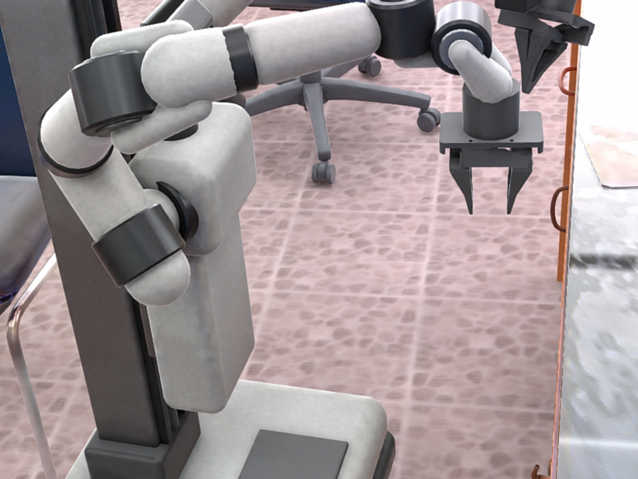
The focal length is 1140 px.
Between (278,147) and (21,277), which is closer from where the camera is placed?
(21,277)

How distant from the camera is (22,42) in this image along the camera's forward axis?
4.473 ft

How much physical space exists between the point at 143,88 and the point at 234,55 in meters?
0.096

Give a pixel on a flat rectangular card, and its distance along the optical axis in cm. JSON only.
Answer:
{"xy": [625, 161], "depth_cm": 140.7}

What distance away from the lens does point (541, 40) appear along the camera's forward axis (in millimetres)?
1382

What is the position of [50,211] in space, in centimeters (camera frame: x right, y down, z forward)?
(-35.5, -3.7, 150.3)

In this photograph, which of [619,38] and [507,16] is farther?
[619,38]

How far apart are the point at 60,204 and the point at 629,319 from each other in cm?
74.2

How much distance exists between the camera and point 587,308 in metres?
1.179

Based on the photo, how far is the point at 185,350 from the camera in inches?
60.38

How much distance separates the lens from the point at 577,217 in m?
1.318

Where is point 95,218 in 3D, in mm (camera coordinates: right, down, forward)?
(-260, -24, 1323)

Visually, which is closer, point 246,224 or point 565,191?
point 565,191

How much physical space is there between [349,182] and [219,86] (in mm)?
1785

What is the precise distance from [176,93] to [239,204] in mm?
432

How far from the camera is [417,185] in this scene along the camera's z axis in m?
2.808

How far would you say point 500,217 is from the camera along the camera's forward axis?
2.668 metres

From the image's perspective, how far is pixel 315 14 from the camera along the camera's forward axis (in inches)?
42.43
